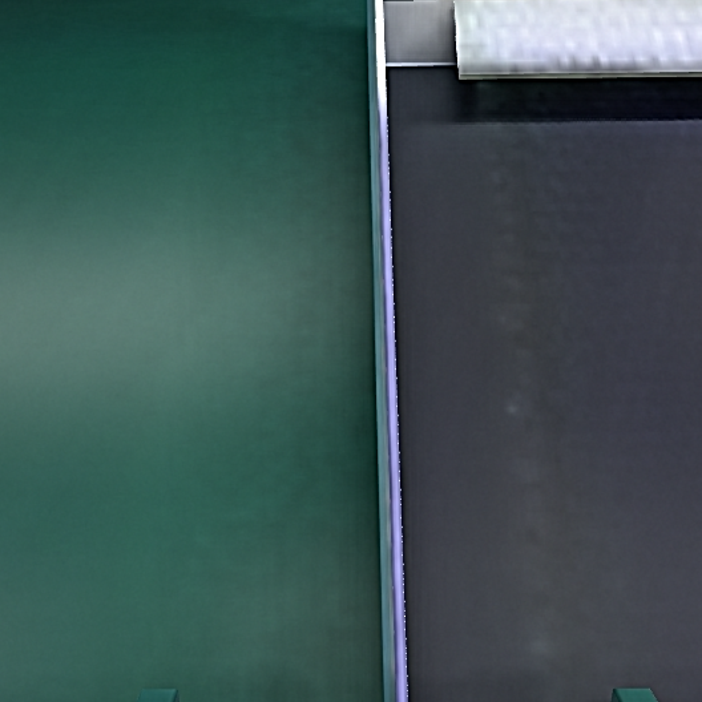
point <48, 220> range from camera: 7.6 inches
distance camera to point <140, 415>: 6.7 inches
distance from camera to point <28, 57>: 8.4 inches
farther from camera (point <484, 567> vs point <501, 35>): Point <501, 35>
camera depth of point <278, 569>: 6.2 inches
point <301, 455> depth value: 6.6 inches
